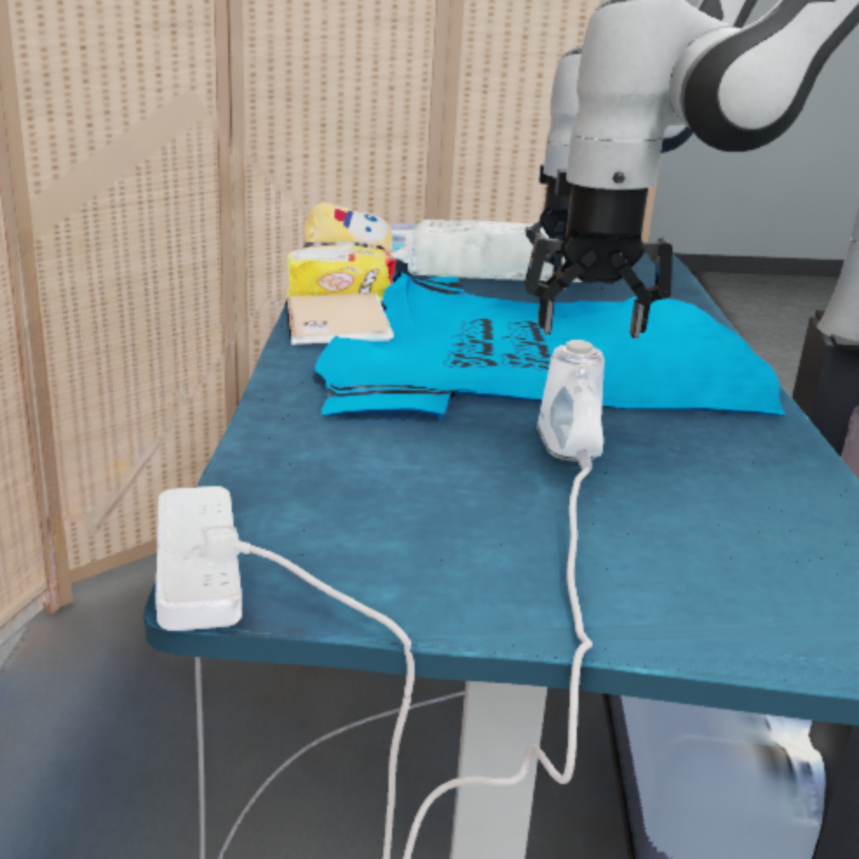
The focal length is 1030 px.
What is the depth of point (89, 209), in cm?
204.2
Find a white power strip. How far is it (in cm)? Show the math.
Position in the image: (206, 600)
Opposite edges: (157, 558), (236, 558)
Span in the image = 236 − 157 = 79 px
Real span ≈ 7.1 cm
Distance = focal length × real span / span in the image = 1030 × 7.1 / 79 = 92.6 cm
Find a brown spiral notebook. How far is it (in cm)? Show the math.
Position in the image: (330, 316)
Opposite edges: (287, 320), (386, 316)
Span in the image = √((386 − 287)² + (320 − 316)²) = 99 px
Real span ≈ 15.3 cm
Distance = focal length × real span / span in the image = 1030 × 15.3 / 99 = 159.2 cm
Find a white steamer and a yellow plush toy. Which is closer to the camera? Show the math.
White steamer: pixel (577, 384), depth ≈ 113.1 cm
Yellow plush toy: pixel (328, 229), depth ≈ 186.5 cm
Comparison: 113.1 < 186.5
Closer to the camera: white steamer
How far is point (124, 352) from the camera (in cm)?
220.4
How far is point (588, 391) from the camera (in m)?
1.10
